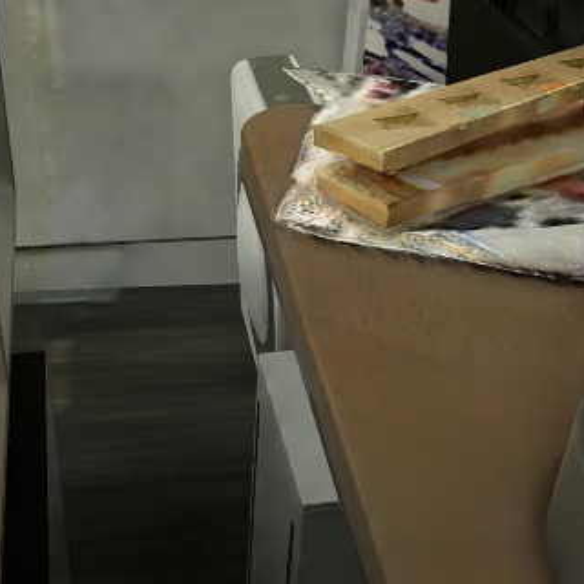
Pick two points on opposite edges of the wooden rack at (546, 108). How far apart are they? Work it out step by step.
Real size: about 6.7 cm
Edge pixels: (465, 80), (498, 191)
Size in the image = sqrt((498 - 465)^2 + (191 - 80)^2) = 116 px
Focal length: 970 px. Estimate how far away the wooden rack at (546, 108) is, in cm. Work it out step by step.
Distance = focal length * real size / size in the image = 970 * 6.7 / 116 = 56.0 cm
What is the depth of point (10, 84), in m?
1.604
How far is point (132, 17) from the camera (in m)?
1.562
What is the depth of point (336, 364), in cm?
40.9
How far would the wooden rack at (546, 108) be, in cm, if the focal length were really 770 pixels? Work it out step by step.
Distance = focal length * real size / size in the image = 770 * 6.7 / 116 = 44.5 cm
